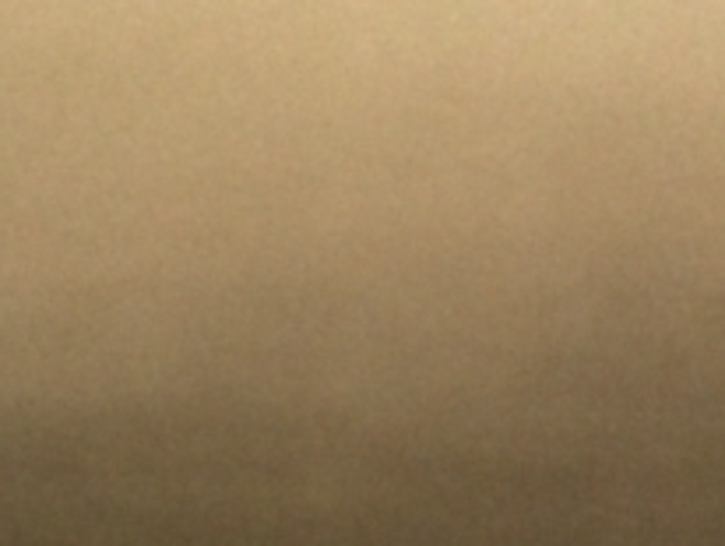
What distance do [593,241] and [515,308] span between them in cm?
1.2

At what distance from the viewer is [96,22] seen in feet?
0.341

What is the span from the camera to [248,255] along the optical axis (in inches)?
4.22

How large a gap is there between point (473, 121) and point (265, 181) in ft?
0.079

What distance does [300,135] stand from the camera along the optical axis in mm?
103

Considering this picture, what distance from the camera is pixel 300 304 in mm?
108

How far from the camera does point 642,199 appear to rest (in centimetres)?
9.9

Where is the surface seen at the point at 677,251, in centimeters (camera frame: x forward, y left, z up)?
(10.0, -3.5, 0.2)

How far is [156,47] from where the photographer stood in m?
0.103

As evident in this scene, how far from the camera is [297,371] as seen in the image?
11.2cm

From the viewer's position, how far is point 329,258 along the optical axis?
106 millimetres

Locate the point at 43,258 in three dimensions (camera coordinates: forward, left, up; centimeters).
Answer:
(11.0, 3.5, 0.2)

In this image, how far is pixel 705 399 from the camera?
10.7 centimetres

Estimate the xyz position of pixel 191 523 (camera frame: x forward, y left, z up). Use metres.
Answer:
(0.125, 0.021, -0.030)
